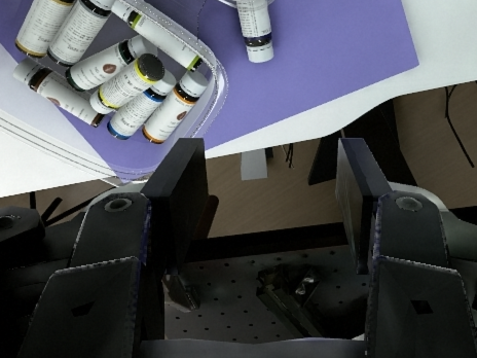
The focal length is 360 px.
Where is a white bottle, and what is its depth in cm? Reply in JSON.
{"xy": [251, 28], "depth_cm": 28.6}
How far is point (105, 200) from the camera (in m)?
0.073
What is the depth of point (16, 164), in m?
0.386
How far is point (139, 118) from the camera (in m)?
0.328
